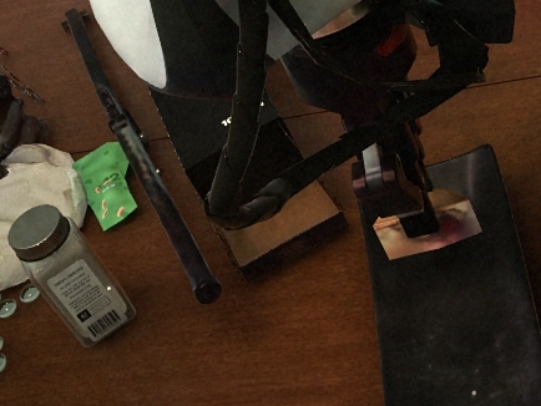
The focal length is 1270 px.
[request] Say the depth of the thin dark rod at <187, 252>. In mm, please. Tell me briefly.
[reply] The depth is 872 millimeters.
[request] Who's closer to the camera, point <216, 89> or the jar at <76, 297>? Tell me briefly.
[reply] Point <216, 89>, I think.
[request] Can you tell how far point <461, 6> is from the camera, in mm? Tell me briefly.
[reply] Maybe 635 millimeters.
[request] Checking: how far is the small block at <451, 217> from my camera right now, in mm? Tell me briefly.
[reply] It's roughly 799 millimeters from the lens.
